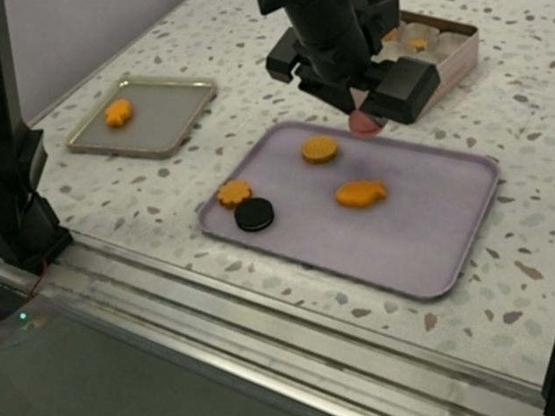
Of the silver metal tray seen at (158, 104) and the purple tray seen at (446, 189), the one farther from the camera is the silver metal tray.
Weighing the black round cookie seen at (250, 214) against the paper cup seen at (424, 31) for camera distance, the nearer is the black round cookie.
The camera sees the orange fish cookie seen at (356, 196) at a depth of 68 centimeters.
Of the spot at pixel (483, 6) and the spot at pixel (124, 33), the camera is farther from the spot at pixel (124, 33).
